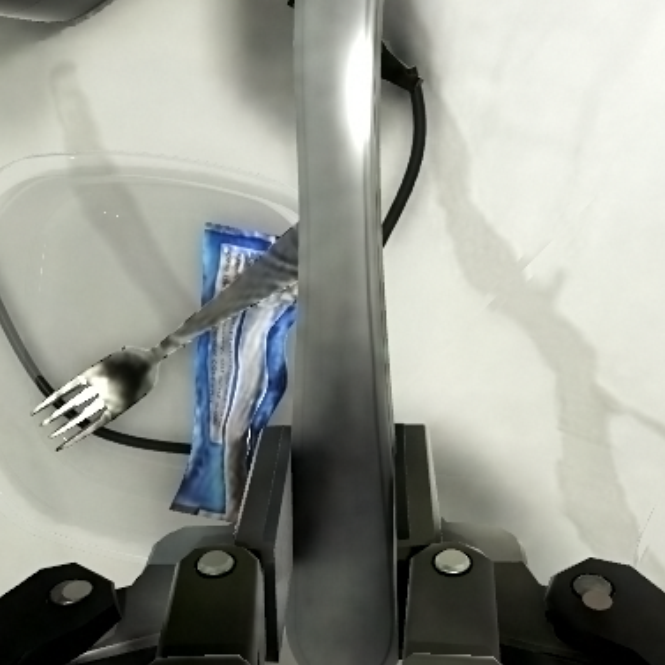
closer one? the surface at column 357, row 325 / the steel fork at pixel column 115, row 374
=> Of the surface at column 357, row 325 and the steel fork at pixel column 115, row 374, the camera is closer to the surface at column 357, row 325.
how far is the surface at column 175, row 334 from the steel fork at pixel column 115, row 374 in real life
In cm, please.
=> Between the steel fork at pixel column 115, row 374 and the surface at column 175, row 334, the distance is 4.5 cm.
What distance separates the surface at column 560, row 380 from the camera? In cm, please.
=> From the lens, the surface at column 560, row 380 is about 40.0 cm away.
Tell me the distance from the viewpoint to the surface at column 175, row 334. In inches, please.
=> Measured from the camera, the surface at column 175, row 334 is 16.4 in away.
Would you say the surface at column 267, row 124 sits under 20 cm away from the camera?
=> no
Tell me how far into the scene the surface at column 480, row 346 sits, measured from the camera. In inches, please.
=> Measured from the camera, the surface at column 480, row 346 is 15.9 in away.
